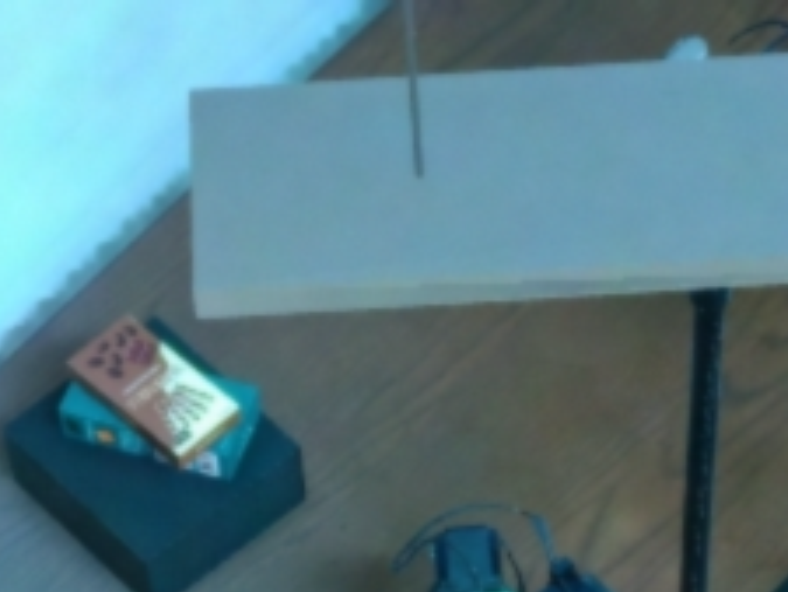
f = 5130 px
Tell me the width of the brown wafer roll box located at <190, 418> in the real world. 0.08 m.
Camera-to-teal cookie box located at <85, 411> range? 4.57 m.
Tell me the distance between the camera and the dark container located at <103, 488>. 4.57 m.
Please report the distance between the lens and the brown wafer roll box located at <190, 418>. 4.53 m.
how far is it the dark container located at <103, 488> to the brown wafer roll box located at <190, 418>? 0.11 m.
